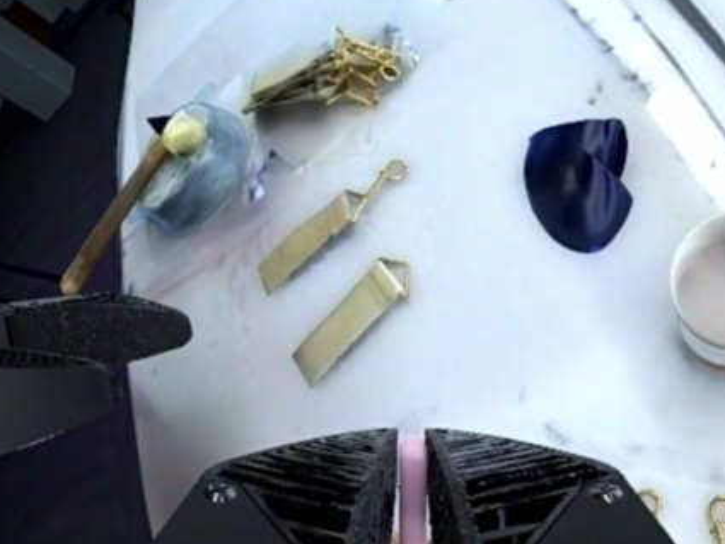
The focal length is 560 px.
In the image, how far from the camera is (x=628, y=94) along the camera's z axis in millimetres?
351

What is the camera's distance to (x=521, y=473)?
0.270 feet

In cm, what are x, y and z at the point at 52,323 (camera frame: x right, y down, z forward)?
(-12.5, 2.3, 20.5)

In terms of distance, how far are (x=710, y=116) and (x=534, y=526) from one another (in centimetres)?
34.9

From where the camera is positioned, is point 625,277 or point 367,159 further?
point 367,159

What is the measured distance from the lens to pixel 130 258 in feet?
2.076

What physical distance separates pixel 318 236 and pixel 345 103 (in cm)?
13.9

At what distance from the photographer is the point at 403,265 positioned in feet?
1.348

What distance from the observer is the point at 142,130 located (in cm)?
72.6

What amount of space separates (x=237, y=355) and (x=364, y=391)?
0.137m

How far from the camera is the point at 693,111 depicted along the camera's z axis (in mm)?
320

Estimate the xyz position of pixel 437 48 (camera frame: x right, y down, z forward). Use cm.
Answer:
(6.5, -19.6, 46.6)

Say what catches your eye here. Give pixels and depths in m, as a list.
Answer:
- blue-grey cylinder (210, 183): 0.530 m
- brown handled hammer (181, 133): 0.508 m
- cylindrical container (722, 289): 0.240 m
- pink stick (413, 454): 0.107 m
- bundled tan strap (306, 72): 0.489 m

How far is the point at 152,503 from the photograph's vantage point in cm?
48.8

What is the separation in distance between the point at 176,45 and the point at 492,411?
2.291 ft

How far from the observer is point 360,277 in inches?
17.05

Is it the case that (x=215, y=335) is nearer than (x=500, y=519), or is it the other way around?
(x=500, y=519)

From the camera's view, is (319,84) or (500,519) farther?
(319,84)
